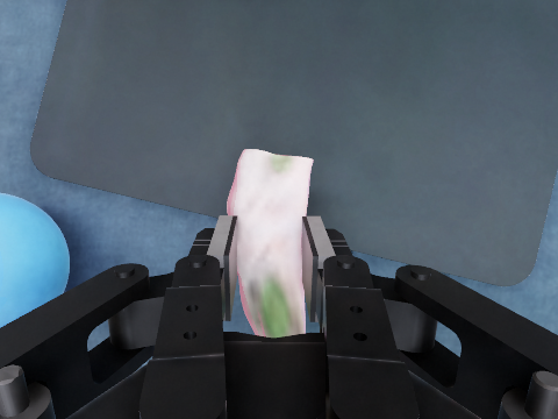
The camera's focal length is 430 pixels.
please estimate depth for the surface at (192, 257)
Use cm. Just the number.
11
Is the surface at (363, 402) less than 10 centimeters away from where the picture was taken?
yes
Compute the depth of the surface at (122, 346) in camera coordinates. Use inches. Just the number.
4
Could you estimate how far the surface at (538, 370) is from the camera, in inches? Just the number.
3
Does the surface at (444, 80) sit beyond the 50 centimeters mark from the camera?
no
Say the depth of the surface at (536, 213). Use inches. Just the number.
8
